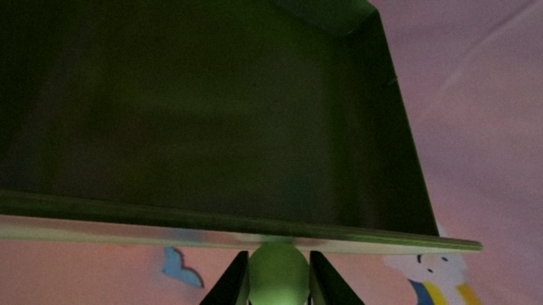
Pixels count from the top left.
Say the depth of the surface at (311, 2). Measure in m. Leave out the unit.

0.203

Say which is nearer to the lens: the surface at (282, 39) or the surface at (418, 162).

surface at (418, 162)

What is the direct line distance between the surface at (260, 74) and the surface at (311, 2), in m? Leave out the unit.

0.093

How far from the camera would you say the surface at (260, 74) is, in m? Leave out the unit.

0.163

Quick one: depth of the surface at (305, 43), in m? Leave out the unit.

0.203

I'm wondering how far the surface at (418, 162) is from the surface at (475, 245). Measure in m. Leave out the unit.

0.059

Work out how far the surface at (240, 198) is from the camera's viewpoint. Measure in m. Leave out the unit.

0.123

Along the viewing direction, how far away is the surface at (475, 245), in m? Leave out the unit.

0.101

